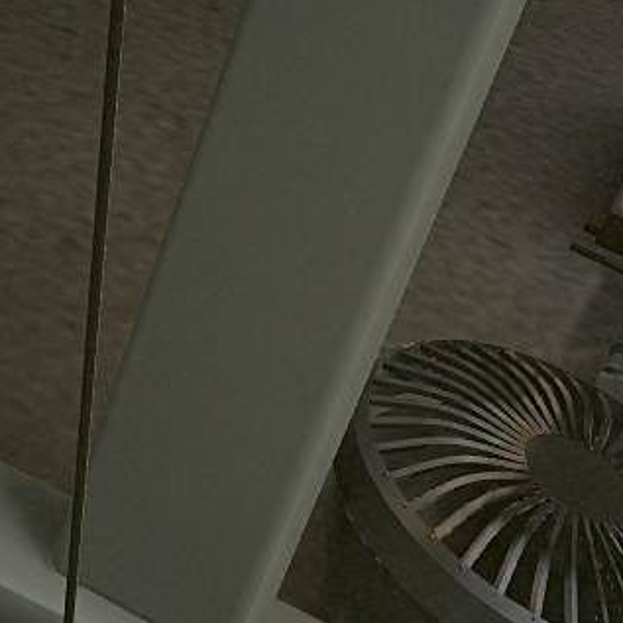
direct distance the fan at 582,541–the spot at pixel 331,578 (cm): 11
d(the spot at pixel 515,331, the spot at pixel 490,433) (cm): 31
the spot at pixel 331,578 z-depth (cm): 86
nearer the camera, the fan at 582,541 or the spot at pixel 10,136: fan at 582,541
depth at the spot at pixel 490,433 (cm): 86
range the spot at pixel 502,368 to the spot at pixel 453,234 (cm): 34
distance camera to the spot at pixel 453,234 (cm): 125
